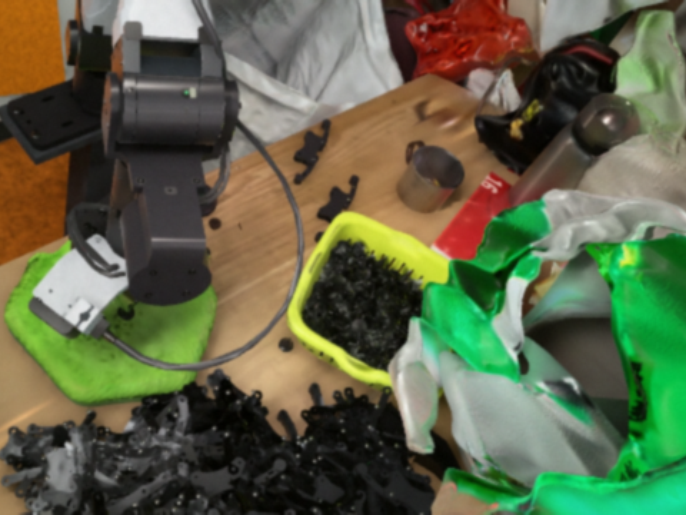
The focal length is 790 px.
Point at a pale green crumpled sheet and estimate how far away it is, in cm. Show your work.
Location: (653, 80)
Edges: (645, 10), (656, 147)
Apparent span = sqrt((656 - 645)^2 + (147 - 10)^2) = 137 px
Real span: about 16.2 cm
Distance from the camera = focal length * real span / apparent span = 790 * 16.2 / 137 = 93.4 cm
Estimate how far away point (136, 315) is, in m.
0.765
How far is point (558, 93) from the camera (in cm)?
97.5
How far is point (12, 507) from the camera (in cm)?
67.1
